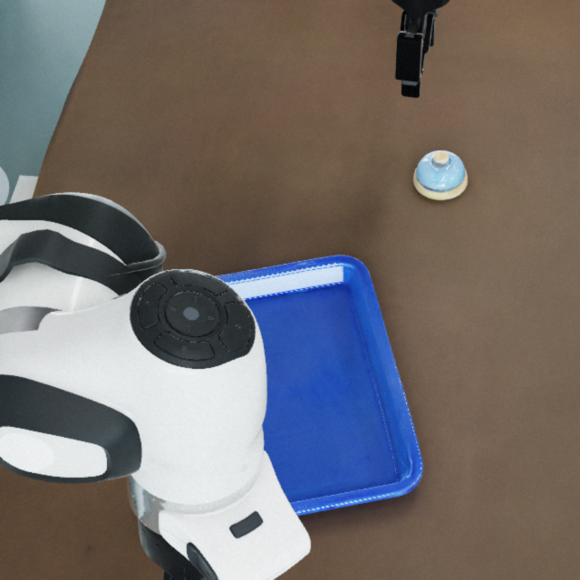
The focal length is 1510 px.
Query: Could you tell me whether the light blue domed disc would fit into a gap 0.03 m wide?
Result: no
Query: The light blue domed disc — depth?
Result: About 1.83 m from the camera.
